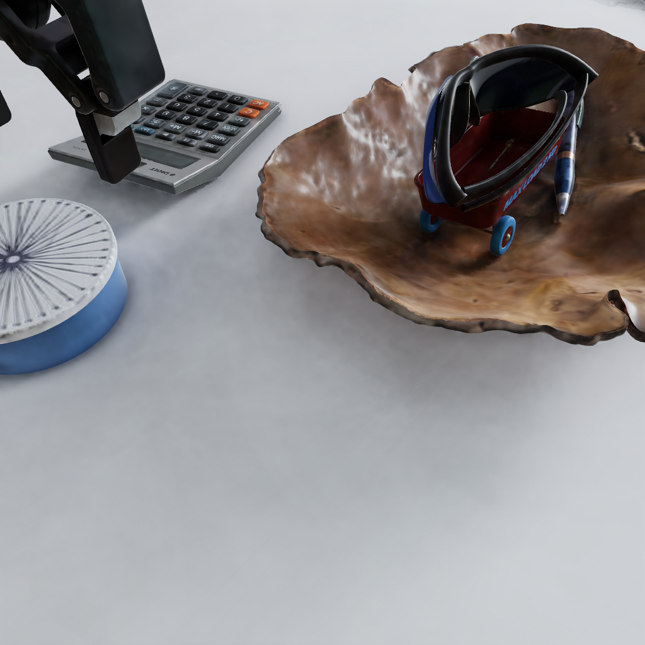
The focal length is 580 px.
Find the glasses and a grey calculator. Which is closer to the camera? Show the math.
Glasses: at (485, 93), depth ≈ 32.0 cm
Grey calculator: at (169, 140), depth ≈ 39.6 cm
Depths: 32.0 < 39.6
Answer: glasses
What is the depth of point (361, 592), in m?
0.217
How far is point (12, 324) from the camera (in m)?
0.263
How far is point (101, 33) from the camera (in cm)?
20.4
